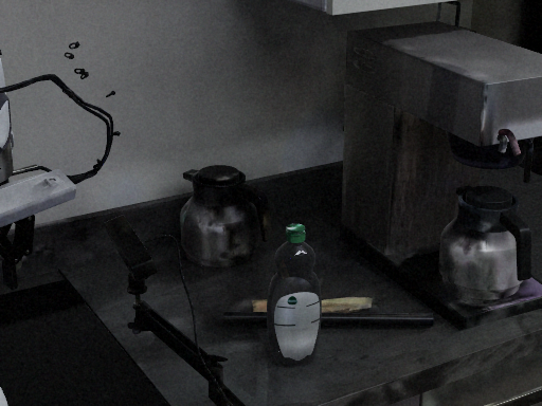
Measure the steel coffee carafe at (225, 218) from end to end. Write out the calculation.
Actual span ~ 20.3 cm
Opposite edges: (223, 164), (228, 267)
Span in pixels = sqrt((228 - 223)**2 + (267 - 164)**2) = 103 px
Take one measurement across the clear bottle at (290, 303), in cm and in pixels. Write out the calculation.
Actual span ~ 8.7 cm
Opposite edges: (266, 303), (321, 303)
Span in pixels = 321 - 266 = 55 px
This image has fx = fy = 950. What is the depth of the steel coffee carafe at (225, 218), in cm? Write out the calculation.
Distance from the camera = focal length * actual span / span in pixels = 950 * 20.3 / 103 = 187.2 cm
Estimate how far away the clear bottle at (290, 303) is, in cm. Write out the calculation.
Distance from the camera = focal length * actual span / span in pixels = 950 * 8.7 / 55 = 150.3 cm
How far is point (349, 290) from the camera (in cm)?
176.9
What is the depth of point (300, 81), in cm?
202.5
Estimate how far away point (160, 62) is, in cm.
184.3
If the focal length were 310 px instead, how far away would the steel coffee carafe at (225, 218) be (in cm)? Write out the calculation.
Distance from the camera = focal length * actual span / span in pixels = 310 * 20.3 / 103 = 61.1 cm
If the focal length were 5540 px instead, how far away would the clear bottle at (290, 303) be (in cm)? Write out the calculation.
Distance from the camera = focal length * actual span / span in pixels = 5540 * 8.7 / 55 = 876.3 cm
